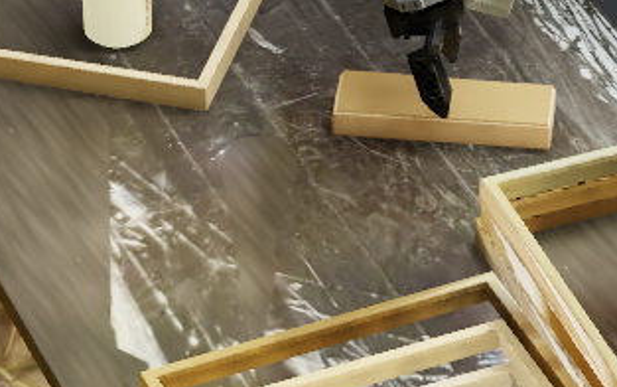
**Question:** Depth to the light brown rectangular block at (399, 99), please.
**Answer:** ~3.4 m.

**Question:** What distance is the point at (109, 34) from the camera at?
**Answer:** ~3.5 m.

**Question:** Along the viewing direction, how far away is the point at (426, 137)?
**Answer:** ~3.4 m.

**Question:** Need depth of the point at (241, 32) from the camera.
**Answer:** ~3.5 m.

**Question:** In three-dimensional space, how far apart are the point at (241, 32) and the point at (489, 133)?
**Answer:** ~0.3 m.

**Question:** how far away is the point at (489, 133) from the camera in this shot
**Answer:** ~3.4 m.

